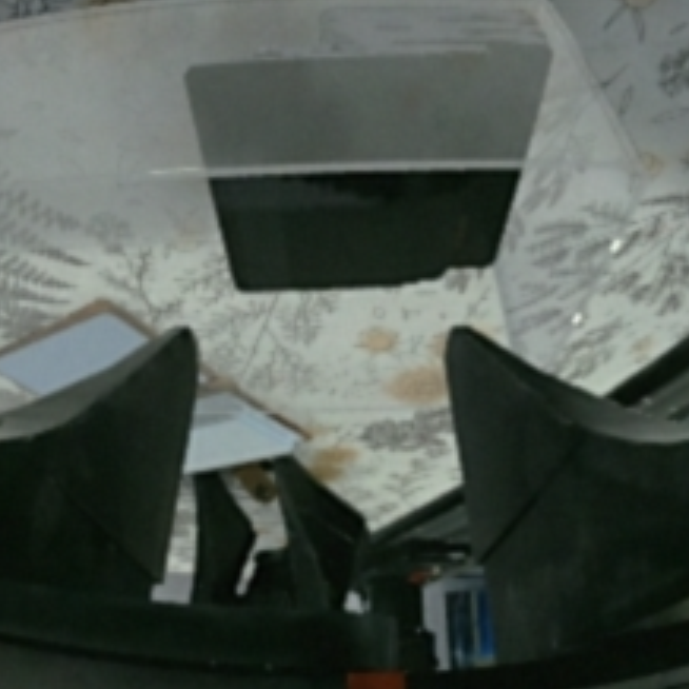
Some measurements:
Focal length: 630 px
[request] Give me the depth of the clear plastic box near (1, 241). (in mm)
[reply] 202 millimeters or so.
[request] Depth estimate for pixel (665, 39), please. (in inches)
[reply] It's roughly 5.7 inches from the lens.
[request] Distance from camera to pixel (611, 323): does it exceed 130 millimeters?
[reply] yes
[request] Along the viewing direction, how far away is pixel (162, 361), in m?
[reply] 0.121 meters, roughly.
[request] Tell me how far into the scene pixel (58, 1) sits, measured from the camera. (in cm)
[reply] It's roughly 12.8 centimeters from the lens.
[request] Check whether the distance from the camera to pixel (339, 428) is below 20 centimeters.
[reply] no
